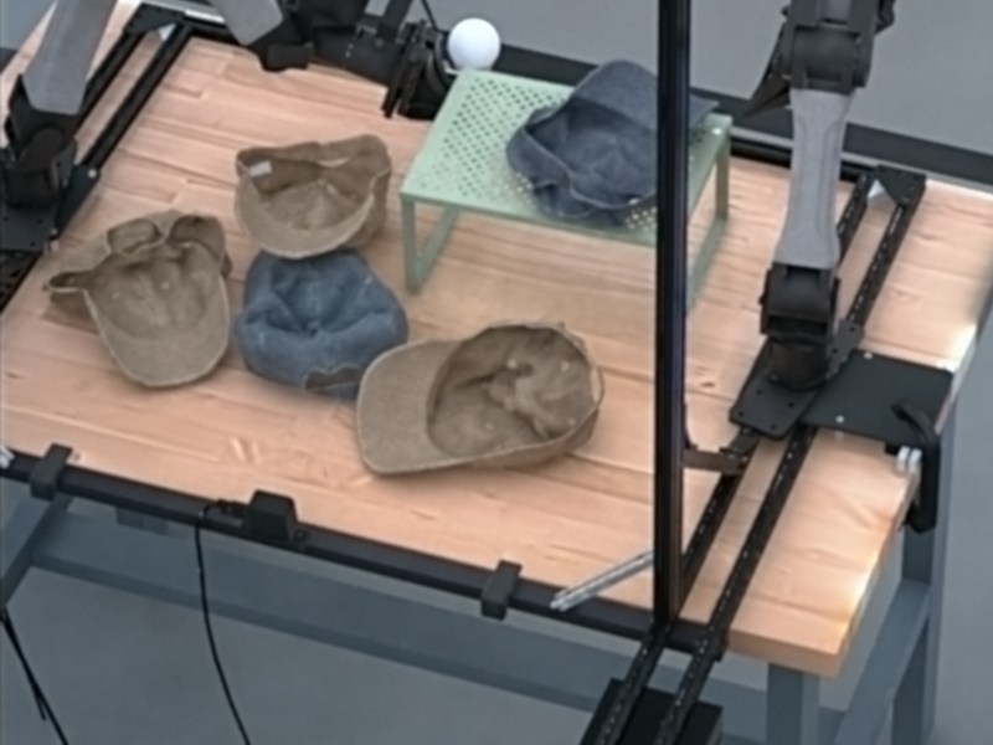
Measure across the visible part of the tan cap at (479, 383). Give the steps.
Actual span ≈ 15.6 cm
Endpoints: (477, 329), (483, 466)
Span in the image = √((483 - 477)² + (466 - 329)²) = 137 px
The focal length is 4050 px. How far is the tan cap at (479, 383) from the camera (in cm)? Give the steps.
Depth = focal length · actual span / span in the image = 4050 · 15.6 / 137 = 461.2 cm
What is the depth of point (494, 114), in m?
4.586
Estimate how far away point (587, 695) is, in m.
4.870
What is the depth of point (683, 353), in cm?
397.4
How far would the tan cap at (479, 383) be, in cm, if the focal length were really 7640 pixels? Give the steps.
Depth = focal length · actual span / span in the image = 7640 · 15.6 / 137 = 870.0 cm
